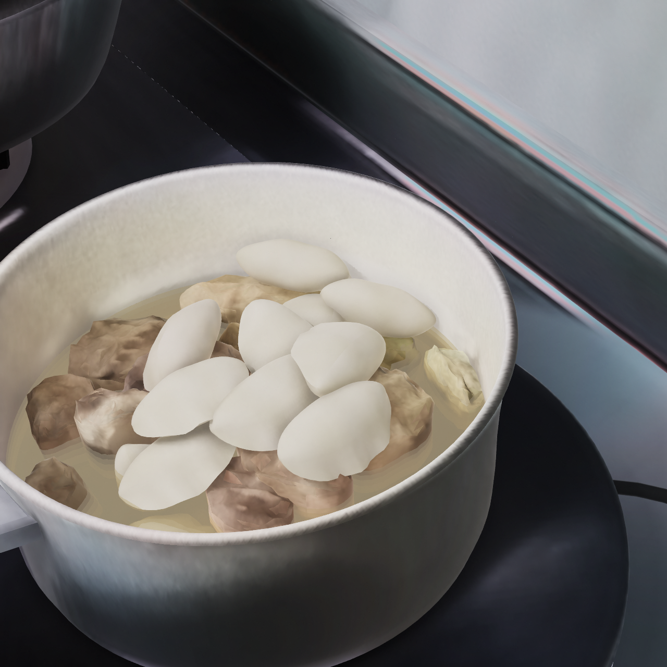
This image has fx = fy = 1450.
Operator: the depth at the dumpling seen at column 316, row 442?
Robot: Approximately 48.1 cm.
Operator: For my depth test, please say which of the spot at column 541, row 540 and the spot at column 444, row 469 is the farther object.
Robot: The spot at column 541, row 540.
Operator: Give me the range from the camera to the dumplings seen at column 332, row 358.
Robot: Approximately 49.9 cm.
Operator: hey which is further back, the spot at column 229, row 243 or the spot at column 405, row 557
Robot: The spot at column 229, row 243.
Operator: Please determine how far apart the dumplings seen at column 332, row 358 and the dumpling seen at column 316, row 442 are.
Robot: Approximately 3.3 cm.
Operator: what depth is the spot at column 129, row 190 at
Robot: Approximately 55.2 cm.
Operator: Quick one: depth of the spot at column 120, row 434?
Robot: Approximately 51.4 cm.
